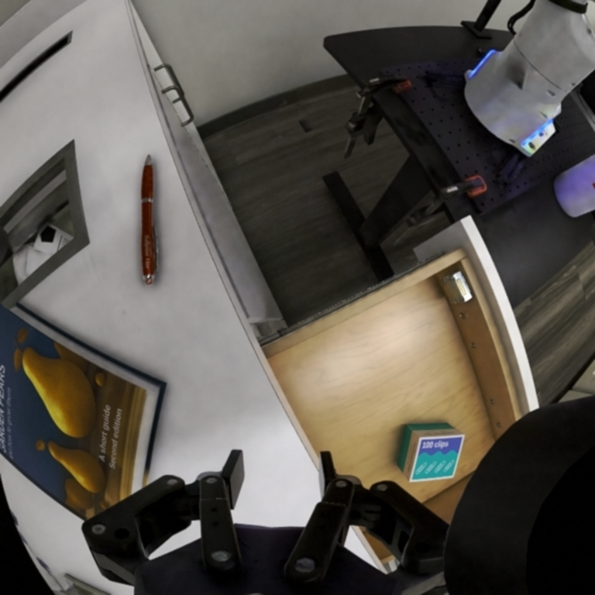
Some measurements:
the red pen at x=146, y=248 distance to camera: 232 mm
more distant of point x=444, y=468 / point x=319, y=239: point x=319, y=239
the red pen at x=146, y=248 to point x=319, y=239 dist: 944 mm
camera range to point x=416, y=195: 562 mm
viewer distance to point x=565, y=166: 371 mm
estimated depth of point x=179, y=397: 235 mm
